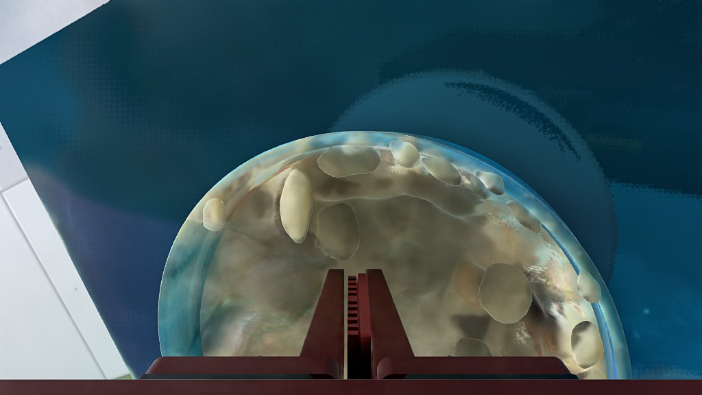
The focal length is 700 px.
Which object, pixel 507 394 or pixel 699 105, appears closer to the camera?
pixel 507 394

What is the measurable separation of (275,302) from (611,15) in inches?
4.58

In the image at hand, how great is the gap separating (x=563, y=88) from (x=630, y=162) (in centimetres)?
2.7

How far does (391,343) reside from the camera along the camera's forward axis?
12.5 centimetres

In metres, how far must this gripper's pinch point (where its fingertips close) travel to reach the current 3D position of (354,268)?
0.022

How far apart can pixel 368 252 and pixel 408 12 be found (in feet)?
0.221

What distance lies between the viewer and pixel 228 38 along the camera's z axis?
215 millimetres

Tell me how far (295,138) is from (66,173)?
0.091m

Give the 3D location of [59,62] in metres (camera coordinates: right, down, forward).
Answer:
(-0.098, -0.046, 0.237)

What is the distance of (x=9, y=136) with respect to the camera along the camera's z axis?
0.831 feet

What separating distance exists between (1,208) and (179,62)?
3.972 ft

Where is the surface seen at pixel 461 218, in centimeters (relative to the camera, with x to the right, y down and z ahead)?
(2.8, 0.5, 18.0)

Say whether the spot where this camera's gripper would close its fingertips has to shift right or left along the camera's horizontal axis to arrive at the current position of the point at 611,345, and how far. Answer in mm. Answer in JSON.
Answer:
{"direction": "right", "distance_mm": 56}

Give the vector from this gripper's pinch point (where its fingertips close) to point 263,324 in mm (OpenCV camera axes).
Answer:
(-26, 7, 23)

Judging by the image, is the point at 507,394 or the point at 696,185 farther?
the point at 696,185

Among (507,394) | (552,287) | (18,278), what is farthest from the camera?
(18,278)

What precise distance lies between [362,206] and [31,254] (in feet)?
4.128

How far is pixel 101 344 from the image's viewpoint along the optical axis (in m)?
1.304

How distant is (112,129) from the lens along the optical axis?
0.783 ft

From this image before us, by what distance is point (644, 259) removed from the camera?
0.196 m

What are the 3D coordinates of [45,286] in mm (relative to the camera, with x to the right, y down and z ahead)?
(-567, 166, 1305)

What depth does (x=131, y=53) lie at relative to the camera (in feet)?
0.746

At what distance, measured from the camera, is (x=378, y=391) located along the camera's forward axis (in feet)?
0.268

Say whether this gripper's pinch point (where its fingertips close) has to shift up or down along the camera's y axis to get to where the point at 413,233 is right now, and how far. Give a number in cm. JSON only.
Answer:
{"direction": "up", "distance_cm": 1.9}

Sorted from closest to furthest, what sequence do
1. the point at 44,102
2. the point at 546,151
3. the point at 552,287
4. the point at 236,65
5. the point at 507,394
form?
1. the point at 507,394
2. the point at 552,287
3. the point at 546,151
4. the point at 236,65
5. the point at 44,102

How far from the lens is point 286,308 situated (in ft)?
0.640

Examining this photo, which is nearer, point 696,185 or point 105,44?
point 696,185
